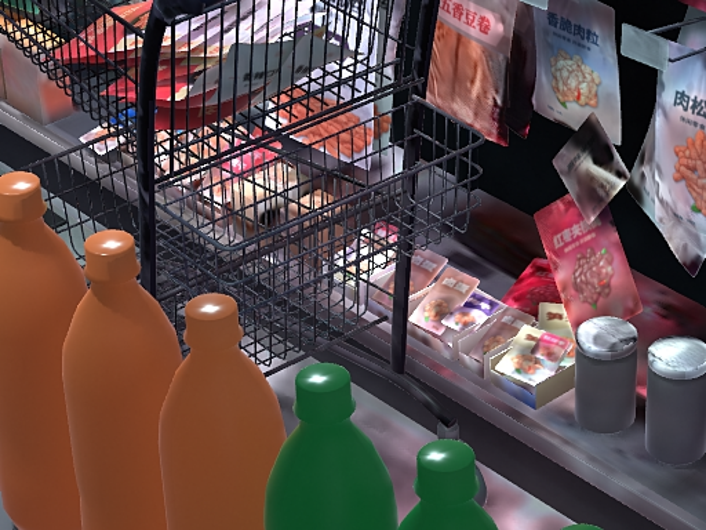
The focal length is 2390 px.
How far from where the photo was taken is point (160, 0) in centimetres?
278.3

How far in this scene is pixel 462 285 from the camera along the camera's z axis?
12.006ft

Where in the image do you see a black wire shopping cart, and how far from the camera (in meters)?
(164, 10), 2.783 meters

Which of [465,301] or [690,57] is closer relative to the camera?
[690,57]

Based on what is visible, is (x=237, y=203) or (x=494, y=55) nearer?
(x=494, y=55)

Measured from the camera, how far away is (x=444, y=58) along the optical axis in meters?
3.60

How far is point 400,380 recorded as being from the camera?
3.57 m

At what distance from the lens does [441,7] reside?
141.00 inches

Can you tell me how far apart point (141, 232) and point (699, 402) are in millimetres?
821

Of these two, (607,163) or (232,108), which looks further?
(607,163)

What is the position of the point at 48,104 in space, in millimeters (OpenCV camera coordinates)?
(-540, -285, 4245)

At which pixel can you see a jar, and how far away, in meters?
[615,384], 3.376 meters

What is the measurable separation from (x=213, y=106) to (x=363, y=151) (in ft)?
1.97

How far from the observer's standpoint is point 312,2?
3.15 metres

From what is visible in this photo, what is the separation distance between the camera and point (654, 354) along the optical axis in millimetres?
3301

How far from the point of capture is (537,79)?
3.47 metres

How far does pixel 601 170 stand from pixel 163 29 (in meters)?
0.81

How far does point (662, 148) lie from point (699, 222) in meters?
0.12

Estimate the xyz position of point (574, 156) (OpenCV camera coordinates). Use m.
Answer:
(0.316, -0.155, 3.414)
